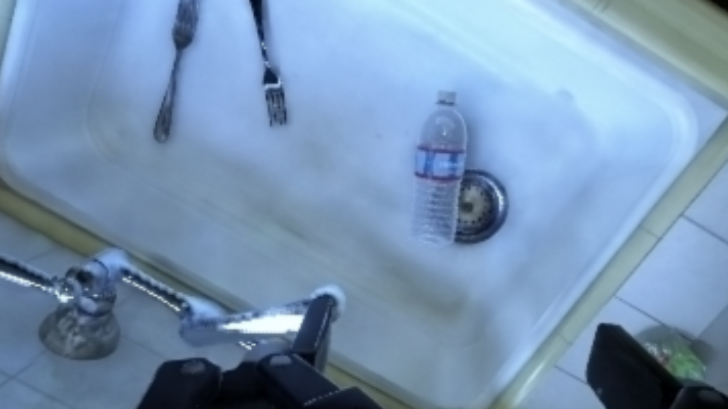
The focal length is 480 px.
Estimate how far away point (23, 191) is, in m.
0.606
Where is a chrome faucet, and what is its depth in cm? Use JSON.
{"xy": [250, 330], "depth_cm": 38.9}
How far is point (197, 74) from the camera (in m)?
0.679
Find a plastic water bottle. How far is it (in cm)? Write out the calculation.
Location: (438, 160)
Edge pixels: (429, 245), (447, 102)
Span in the image = √((447 − 429)² + (245 − 102)²) = 144 px
True span ≈ 18.9 cm
Distance = focal length × true span / span in the image = 480 × 18.9 / 144 = 63.0 cm
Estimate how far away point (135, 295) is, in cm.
58.8
